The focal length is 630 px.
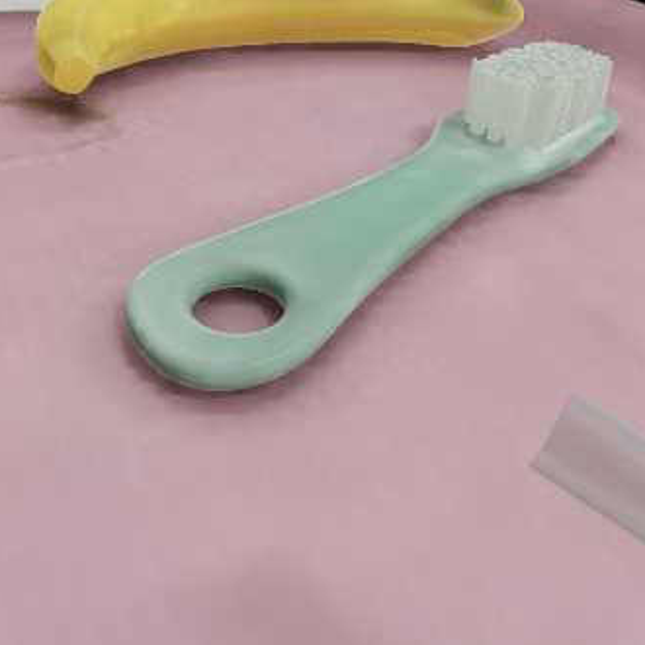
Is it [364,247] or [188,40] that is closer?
[364,247]

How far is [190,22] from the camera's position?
0.181 meters

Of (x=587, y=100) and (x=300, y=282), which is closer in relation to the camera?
(x=300, y=282)

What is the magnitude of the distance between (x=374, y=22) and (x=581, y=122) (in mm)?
88

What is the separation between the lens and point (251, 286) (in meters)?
0.099

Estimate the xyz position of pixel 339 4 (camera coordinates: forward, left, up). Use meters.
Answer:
(0.199, -0.008, 0.108)

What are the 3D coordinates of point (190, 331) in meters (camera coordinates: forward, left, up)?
(0.085, 0.018, -0.001)

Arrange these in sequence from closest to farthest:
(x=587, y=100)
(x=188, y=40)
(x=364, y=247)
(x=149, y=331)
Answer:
1. (x=149, y=331)
2. (x=364, y=247)
3. (x=587, y=100)
4. (x=188, y=40)

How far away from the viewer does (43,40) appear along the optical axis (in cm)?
14.4

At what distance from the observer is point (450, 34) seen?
0.219m

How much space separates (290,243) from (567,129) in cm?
9.7

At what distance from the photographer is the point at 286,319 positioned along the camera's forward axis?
0.089 m

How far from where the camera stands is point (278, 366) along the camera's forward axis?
0.275 feet

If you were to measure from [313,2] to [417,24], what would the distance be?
0.042 metres

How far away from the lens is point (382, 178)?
0.410ft

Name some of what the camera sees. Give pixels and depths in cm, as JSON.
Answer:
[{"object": "green brush", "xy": [561, 116], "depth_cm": 14.6}]

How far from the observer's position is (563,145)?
0.150 meters

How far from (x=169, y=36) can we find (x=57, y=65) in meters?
0.052
